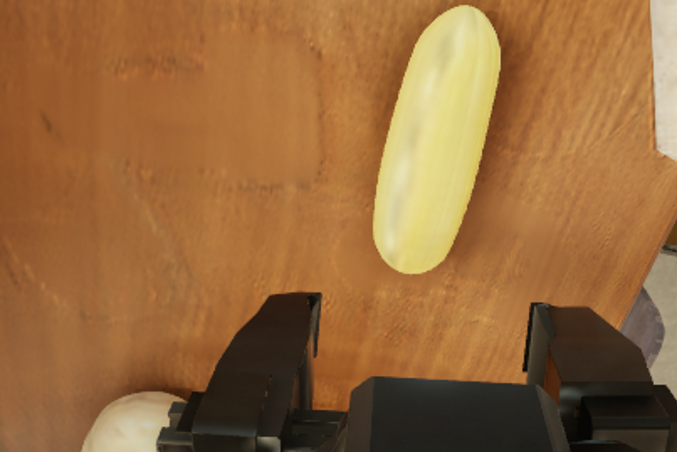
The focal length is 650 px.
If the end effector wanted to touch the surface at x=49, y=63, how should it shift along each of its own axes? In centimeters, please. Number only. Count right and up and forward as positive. -12.0, 4.4, 8.5
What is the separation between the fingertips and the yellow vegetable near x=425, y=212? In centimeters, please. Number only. 5.2
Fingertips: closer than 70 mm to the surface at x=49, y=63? No
